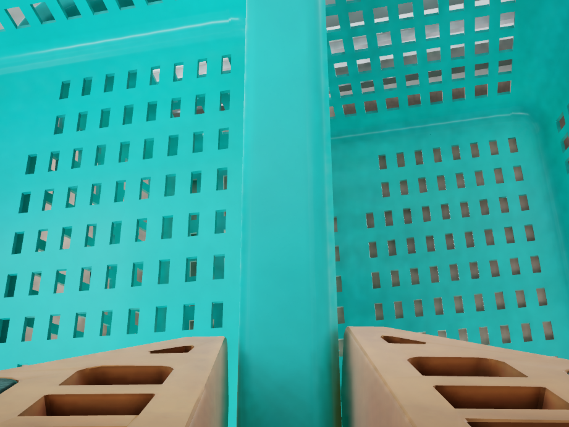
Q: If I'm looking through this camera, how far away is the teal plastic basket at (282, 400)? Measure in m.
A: approximately 0.092 metres
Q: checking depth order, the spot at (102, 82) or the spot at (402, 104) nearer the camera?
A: the spot at (102, 82)
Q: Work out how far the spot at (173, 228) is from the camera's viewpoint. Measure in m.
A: approximately 0.228 metres
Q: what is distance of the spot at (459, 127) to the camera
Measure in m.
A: approximately 0.356 metres
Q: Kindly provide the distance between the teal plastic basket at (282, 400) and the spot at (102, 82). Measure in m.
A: approximately 0.196 metres
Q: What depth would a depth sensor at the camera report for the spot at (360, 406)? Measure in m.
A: approximately 0.085 metres
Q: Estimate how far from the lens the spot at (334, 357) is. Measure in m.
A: approximately 0.096 metres
